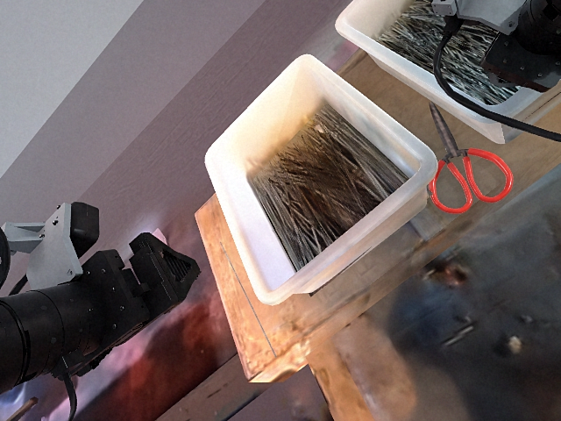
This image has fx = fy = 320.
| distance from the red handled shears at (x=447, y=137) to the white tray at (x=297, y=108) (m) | 0.320 |
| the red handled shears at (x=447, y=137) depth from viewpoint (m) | 0.534 |
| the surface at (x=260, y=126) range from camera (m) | 0.716 |
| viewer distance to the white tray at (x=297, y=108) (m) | 0.718 |
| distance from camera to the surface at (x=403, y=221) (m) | 0.516 |
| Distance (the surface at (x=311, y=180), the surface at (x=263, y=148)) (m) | 0.161 |
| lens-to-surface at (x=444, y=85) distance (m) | 0.313 |
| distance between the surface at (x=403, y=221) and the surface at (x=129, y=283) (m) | 0.415 |
